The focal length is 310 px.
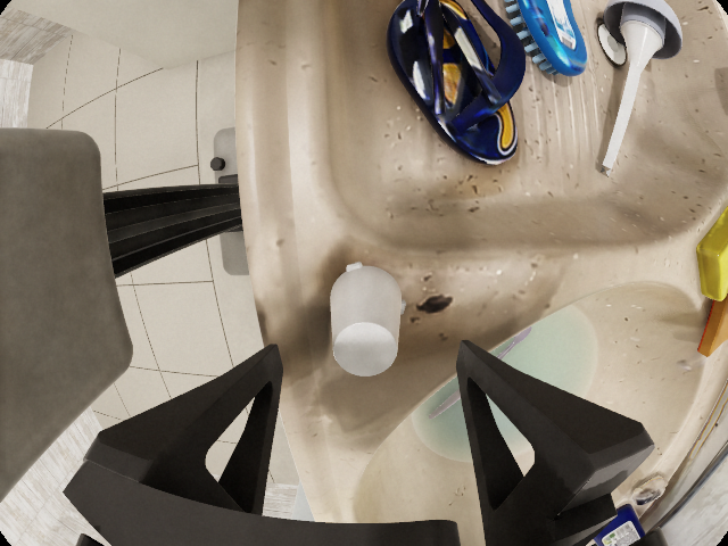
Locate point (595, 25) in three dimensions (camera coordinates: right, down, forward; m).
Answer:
(0.263, -0.281, 0.195)

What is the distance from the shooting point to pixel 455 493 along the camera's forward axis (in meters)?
0.38

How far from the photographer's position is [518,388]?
0.07 meters

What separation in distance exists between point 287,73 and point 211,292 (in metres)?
1.18

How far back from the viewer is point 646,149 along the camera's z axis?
22.9cm

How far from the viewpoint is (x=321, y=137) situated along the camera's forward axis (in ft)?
0.45

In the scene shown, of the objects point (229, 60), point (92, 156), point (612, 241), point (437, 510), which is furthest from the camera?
point (229, 60)

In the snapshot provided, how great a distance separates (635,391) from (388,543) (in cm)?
50.0

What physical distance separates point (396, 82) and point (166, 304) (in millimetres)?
1356

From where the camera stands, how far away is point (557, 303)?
16.0 centimetres

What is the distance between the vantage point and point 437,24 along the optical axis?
13.1 centimetres

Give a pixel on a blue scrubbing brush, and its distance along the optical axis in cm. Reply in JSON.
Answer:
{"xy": [554, 44], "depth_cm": 14.7}

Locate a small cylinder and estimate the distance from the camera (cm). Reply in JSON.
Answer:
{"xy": [364, 292], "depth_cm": 12.8}

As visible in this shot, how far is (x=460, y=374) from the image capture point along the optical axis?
0.11 m

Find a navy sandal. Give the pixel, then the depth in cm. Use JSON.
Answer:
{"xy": [456, 75], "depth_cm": 16.4}

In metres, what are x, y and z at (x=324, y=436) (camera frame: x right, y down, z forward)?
(-0.027, 0.112, 0.190)

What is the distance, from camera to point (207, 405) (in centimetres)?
6.1

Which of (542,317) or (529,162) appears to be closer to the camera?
(542,317)

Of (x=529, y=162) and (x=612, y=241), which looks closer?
(x=612, y=241)

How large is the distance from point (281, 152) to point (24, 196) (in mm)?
137
